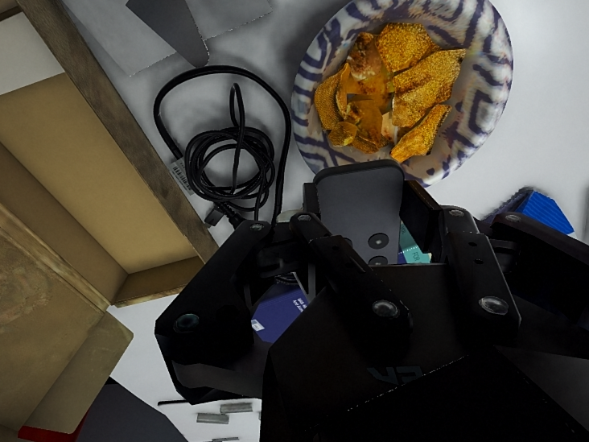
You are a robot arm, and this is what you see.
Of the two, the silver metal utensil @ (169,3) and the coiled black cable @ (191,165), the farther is the coiled black cable.
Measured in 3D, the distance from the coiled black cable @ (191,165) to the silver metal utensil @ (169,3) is 0.107 metres.
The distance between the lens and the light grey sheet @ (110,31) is 0.213 metres.
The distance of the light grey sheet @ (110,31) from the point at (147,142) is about 0.082 metres.
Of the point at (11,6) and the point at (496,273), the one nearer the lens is the point at (496,273).
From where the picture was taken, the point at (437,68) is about 0.224 metres away.
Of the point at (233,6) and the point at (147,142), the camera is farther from the point at (147,142).
